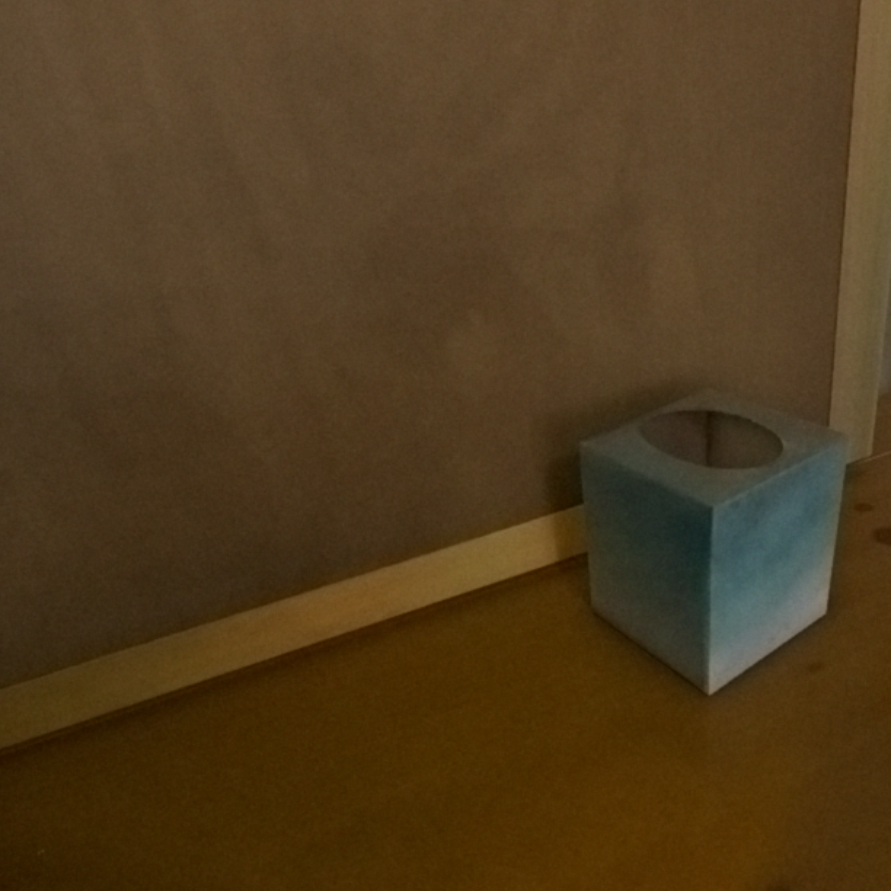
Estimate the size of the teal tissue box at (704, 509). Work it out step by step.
True size ≈ 18.5 cm
Endpoints: (683, 678), (720, 391)
Size in the image = sqrt((720 - 683)^2 + (678 - 391)^2) = 289 px
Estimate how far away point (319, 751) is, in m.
0.43
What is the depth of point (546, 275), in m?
0.46
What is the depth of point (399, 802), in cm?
39.1
